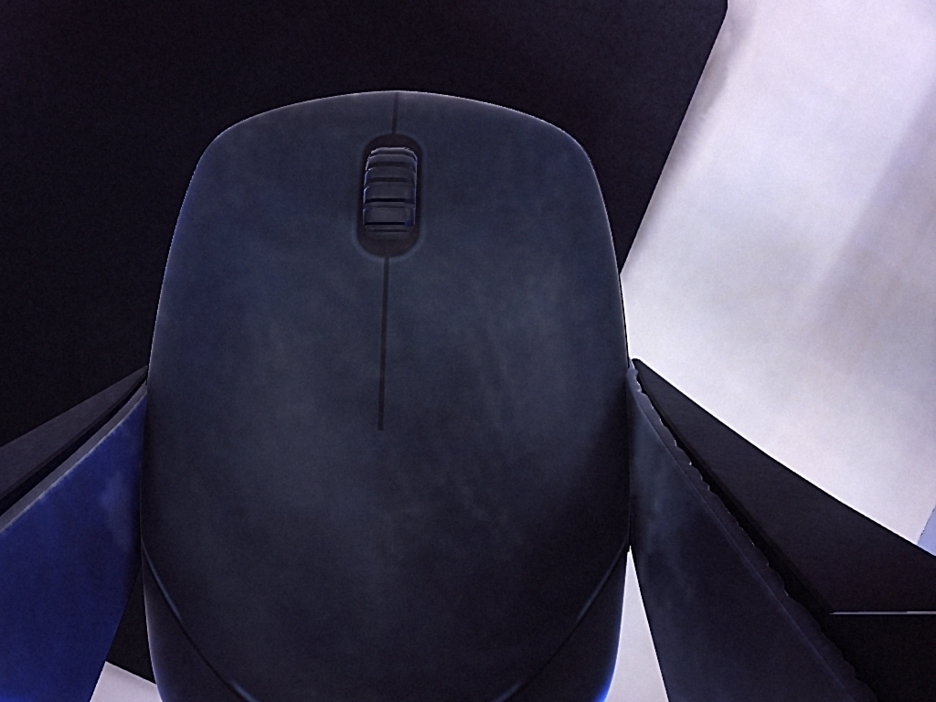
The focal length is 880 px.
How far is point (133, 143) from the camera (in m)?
0.22
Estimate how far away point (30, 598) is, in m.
0.09
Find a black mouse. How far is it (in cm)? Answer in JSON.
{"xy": [413, 542], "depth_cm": 9.4}
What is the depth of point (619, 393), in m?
0.11
